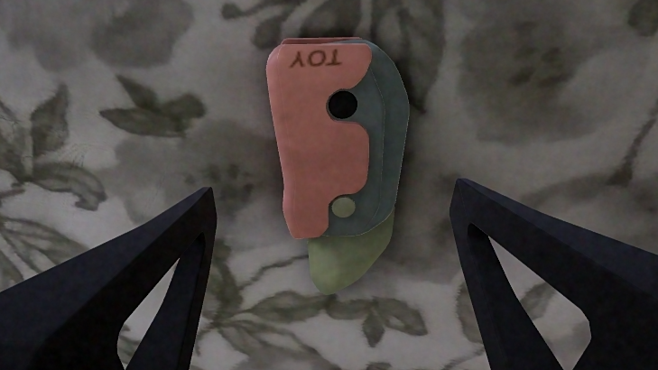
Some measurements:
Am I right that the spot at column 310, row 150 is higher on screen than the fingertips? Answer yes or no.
Yes
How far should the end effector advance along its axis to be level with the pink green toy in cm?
1.6
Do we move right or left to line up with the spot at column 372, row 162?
right
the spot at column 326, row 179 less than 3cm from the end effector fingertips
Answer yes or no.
Yes
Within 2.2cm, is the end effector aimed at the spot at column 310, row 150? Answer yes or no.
Yes
